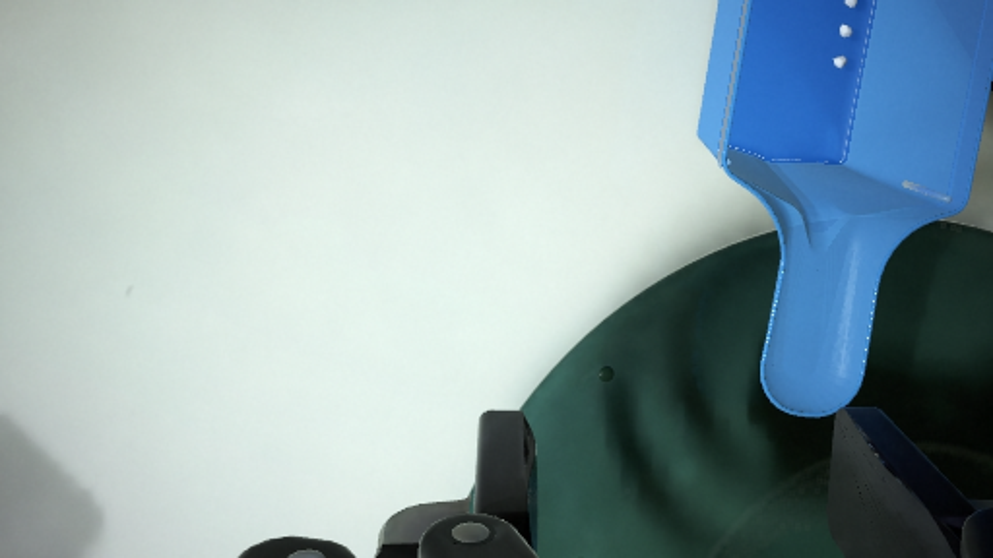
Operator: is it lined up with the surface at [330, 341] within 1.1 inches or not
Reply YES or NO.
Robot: NO
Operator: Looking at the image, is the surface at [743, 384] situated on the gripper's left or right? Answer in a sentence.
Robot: The surface at [743, 384] lies to the gripper's right.
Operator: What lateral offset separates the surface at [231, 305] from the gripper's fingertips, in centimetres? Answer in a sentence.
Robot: The side offset from the fingertips to the surface at [231, 305] works out to 9.4 centimetres left.
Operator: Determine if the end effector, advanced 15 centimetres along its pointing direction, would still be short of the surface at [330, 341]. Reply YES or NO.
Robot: NO
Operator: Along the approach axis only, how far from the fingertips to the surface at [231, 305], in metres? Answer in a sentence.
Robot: The surface at [231, 305] lies ahead of the gripper tips, along the gripper axis, by 0.089 metres.
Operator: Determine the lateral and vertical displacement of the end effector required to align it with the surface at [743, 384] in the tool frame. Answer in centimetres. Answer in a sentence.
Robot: To center the surface at [743, 384] on the tool axis, the gripper moves 3.5 centimetres right and 2.1 centimetres down.
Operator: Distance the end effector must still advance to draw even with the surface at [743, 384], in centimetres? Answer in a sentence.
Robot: Measured along the approach axis, the fingertips are short of the surface at [743, 384] by 9.3 centimetres.
